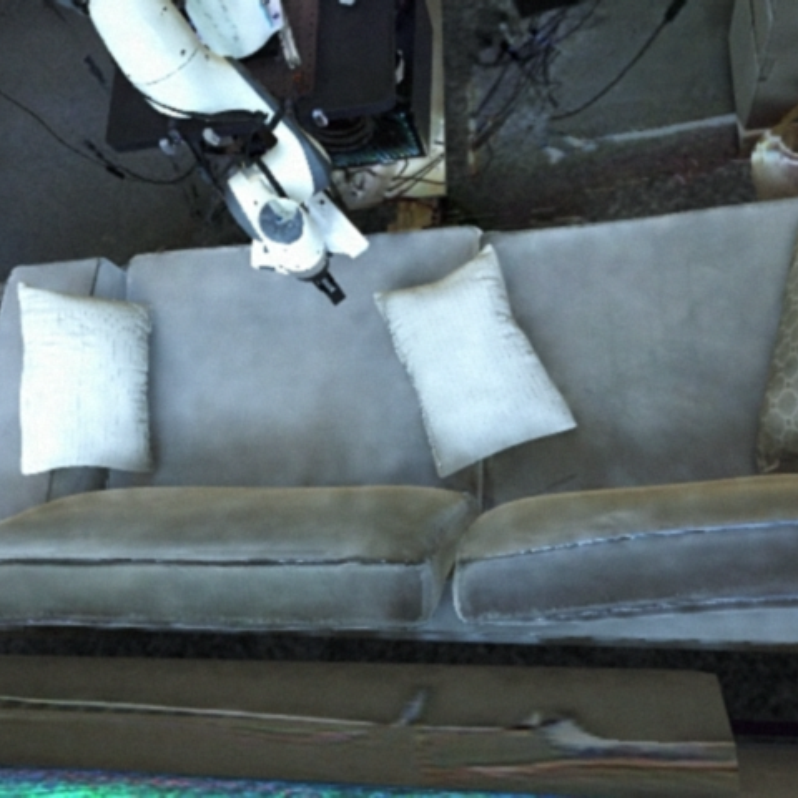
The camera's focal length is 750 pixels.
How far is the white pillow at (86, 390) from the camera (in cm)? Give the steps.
Physical size ~ 36.5 cm
Edges: (86, 295), (86, 465)
Apparent size = 465 - 295 = 170 px
Depth = focal length * physical size / apparent size = 750 * 36.5 / 170 = 161.0 cm
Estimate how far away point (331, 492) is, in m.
1.356
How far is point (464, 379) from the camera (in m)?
1.453
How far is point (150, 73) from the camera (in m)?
0.993
